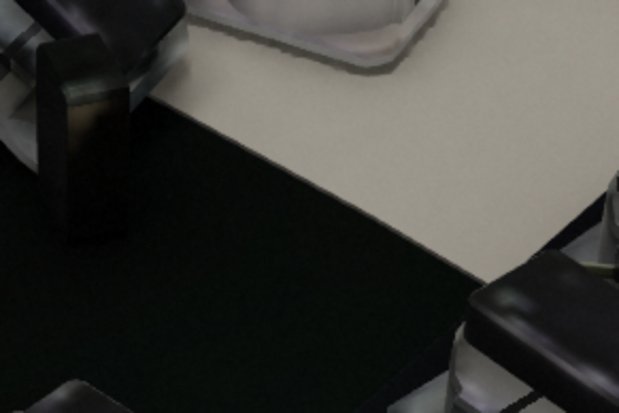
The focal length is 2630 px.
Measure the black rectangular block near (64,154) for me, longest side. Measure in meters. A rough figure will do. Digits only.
0.04
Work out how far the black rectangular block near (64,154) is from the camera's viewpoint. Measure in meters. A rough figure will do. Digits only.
0.49
